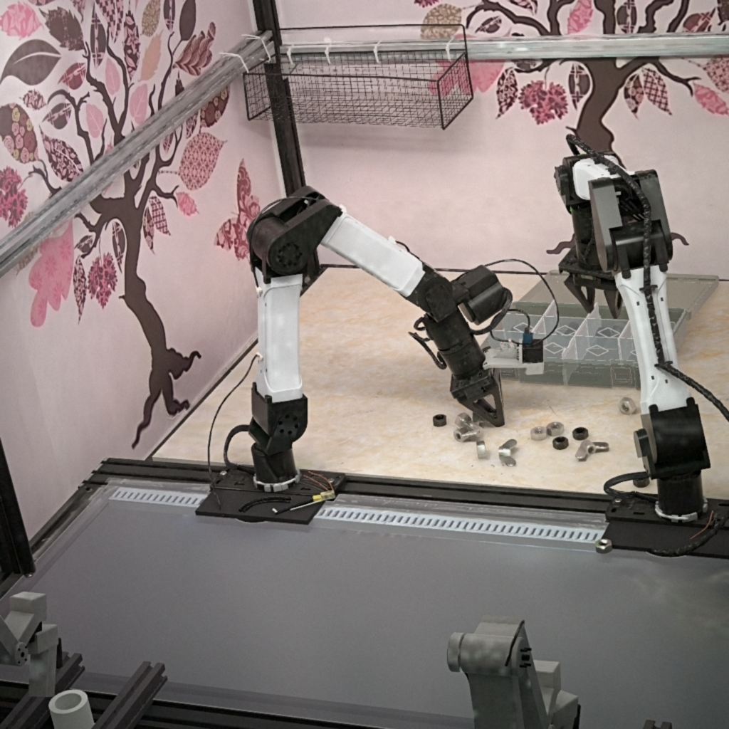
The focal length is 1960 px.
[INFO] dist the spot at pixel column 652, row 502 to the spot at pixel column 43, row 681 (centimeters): 86
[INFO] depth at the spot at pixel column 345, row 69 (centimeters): 346
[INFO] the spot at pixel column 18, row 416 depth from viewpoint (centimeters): 284
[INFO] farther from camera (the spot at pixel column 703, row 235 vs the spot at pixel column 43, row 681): spot at pixel column 703, row 235
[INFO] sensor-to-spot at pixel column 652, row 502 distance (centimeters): 268
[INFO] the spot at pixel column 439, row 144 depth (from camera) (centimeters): 347
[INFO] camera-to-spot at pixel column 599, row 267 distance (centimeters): 293
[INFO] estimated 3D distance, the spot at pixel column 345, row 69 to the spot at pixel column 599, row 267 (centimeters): 75
